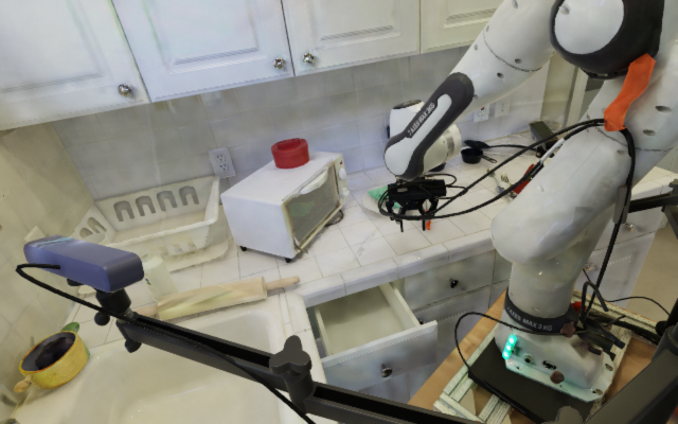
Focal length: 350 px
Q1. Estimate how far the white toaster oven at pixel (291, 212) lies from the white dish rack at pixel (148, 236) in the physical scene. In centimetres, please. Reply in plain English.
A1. The real-world distance between the white dish rack at pixel (148, 236) and the white toaster oven at pixel (291, 212) is approximately 42.2 cm.

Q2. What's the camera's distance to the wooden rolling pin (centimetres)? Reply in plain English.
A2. Relative to the camera, the wooden rolling pin sits at a depth of 89.0 cm.

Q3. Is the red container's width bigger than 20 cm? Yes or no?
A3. No.

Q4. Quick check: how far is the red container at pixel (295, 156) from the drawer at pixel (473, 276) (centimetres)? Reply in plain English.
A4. Straight-line distance, the red container at pixel (295, 156) to the drawer at pixel (473, 276): 67.3 cm.

